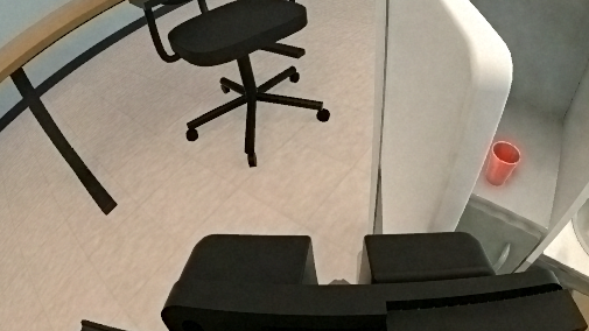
* **the freezer door at (433, 94) range from camera:** 11.9 cm
* **wrist-cam fingertip alignment to the spot at (425, 113):** Right: 3.7 cm, up: 8.2 cm
* **left or right from the gripper to the spot at (506, 237):** Right
